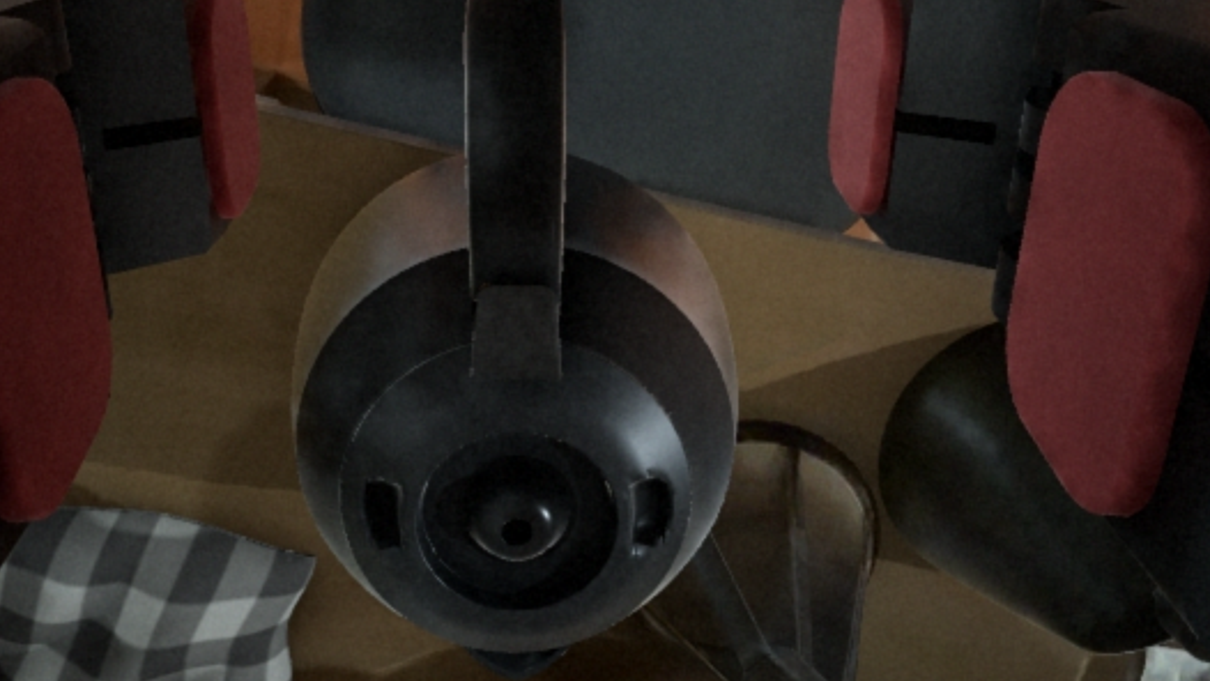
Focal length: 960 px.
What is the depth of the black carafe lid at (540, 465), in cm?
24.8
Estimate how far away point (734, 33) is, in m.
0.607
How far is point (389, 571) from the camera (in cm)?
23.7
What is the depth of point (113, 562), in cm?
35.6
